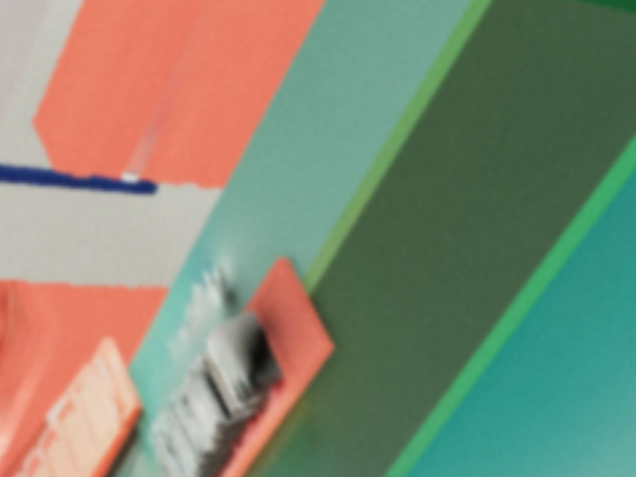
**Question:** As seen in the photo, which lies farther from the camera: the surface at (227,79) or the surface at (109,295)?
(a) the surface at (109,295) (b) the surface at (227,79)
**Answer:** a

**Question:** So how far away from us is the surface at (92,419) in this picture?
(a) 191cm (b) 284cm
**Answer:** b

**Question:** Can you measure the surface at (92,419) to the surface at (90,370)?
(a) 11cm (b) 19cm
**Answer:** a

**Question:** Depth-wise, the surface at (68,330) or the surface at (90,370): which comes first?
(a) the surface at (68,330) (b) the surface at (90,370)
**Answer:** b

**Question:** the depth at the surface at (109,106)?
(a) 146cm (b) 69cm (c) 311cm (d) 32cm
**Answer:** c

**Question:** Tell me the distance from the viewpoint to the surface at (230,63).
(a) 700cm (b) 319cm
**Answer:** b

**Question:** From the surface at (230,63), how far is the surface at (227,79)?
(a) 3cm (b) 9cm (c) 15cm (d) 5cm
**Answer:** d

